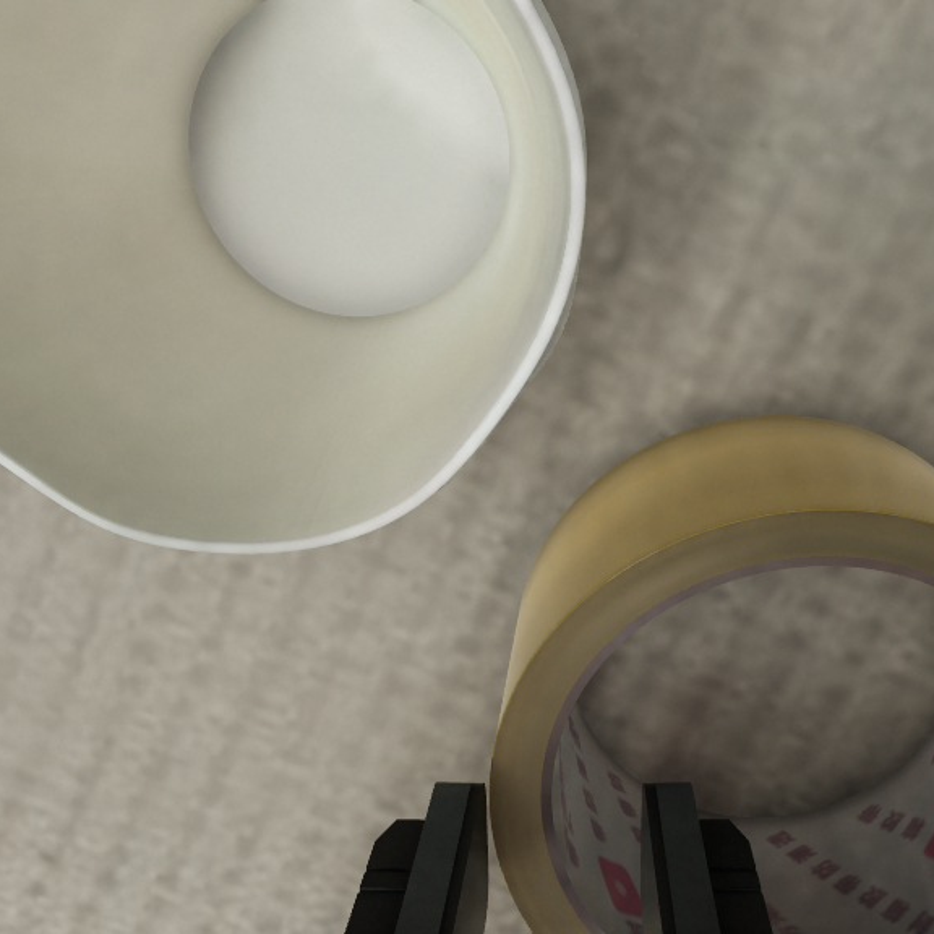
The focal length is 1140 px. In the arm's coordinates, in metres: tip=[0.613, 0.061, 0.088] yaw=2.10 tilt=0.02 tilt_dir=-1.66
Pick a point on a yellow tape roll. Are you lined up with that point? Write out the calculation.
Yellow tape roll: pixel (908, 848)
Where the gripper would land: (576, 659)
Offset right in the image ≈ 0.061 m
Offset up in the image ≈ -0.025 m
Image right, in the arm's axes = (cos(yaw), sin(yaw)) = (cos(2.10), sin(2.10)) = (-0.505, 0.863)
Image up, in the arm's axes = (-sin(yaw), cos(yaw)) = (-0.863, -0.505)
Move = offset right × image right + offset up × image up = 0.061 × (-0.505, 0.863) + (-0.025) × (-0.863, -0.505) = (-0.009, 0.065) m
New position = tip + move = (0.613, 0.061) + (-0.009, 0.065) = (0.604, 0.126) m
Distance to move = √((-0.009)² + 0.065²) = 0.066 m
Lined up (within 0.02 m)? 0.066 ≥ 0.02, so no
